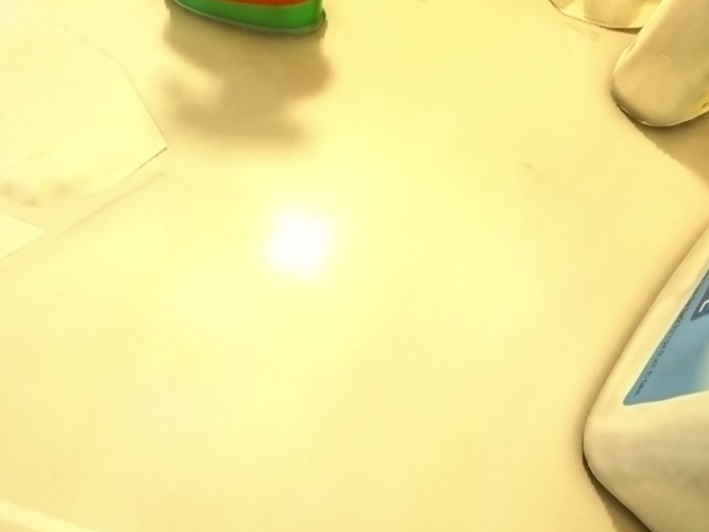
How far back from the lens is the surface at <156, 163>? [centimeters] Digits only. 28.3
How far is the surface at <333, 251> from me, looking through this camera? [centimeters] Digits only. 26.2
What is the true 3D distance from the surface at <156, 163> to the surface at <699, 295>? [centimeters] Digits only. 31.4
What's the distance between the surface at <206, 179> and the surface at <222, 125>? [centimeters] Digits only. 4.2
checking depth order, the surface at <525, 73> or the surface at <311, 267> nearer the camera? surface at <311, 267>
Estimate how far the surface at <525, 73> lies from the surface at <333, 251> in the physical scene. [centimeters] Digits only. 19.8
